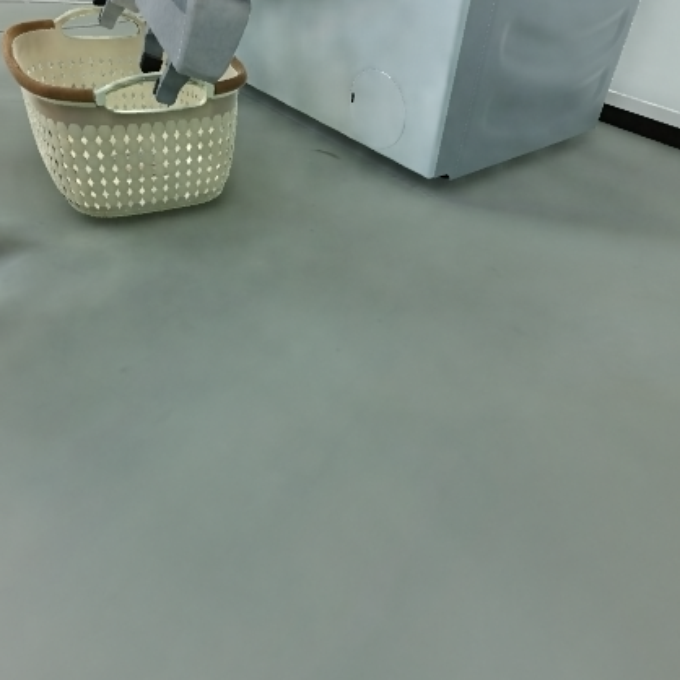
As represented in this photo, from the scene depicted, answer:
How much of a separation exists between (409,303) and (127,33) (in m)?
1.08

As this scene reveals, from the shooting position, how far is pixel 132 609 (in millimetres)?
333

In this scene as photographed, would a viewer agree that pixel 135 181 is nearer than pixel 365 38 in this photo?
Yes

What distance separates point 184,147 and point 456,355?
350 mm

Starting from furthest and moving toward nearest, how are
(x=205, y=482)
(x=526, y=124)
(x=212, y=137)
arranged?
(x=526, y=124)
(x=212, y=137)
(x=205, y=482)

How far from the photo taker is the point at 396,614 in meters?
0.34

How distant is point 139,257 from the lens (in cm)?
56.0

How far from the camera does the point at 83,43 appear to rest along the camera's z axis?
0.68 metres

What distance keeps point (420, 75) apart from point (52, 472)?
0.56m

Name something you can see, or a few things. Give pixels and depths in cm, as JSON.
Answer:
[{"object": "beige laundry basket", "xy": [170, 139], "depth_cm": 55.3}]

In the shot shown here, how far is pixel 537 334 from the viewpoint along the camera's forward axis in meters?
0.54

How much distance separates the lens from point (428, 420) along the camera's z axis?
0.45m

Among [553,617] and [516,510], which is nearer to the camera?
[553,617]

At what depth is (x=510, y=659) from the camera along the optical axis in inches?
13.17

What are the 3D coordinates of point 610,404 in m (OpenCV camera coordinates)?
(0.226, 0.049, 0.479)

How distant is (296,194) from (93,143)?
0.825 feet

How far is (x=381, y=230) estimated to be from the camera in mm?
649

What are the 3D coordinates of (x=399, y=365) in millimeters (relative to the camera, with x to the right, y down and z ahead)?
(51, 17, 487)
